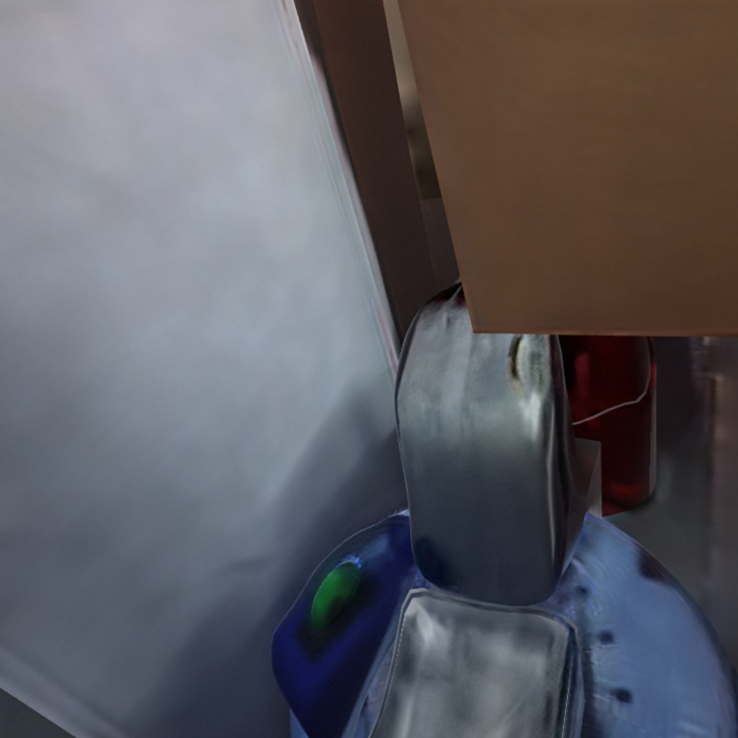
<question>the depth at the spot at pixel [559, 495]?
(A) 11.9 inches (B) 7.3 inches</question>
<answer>(A) 11.9 inches</answer>
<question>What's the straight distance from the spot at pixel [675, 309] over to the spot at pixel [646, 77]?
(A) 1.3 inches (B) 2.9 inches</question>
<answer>(B) 2.9 inches</answer>
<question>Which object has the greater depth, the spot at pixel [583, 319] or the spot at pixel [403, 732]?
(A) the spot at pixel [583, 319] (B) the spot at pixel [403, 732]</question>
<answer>(B) the spot at pixel [403, 732]</answer>
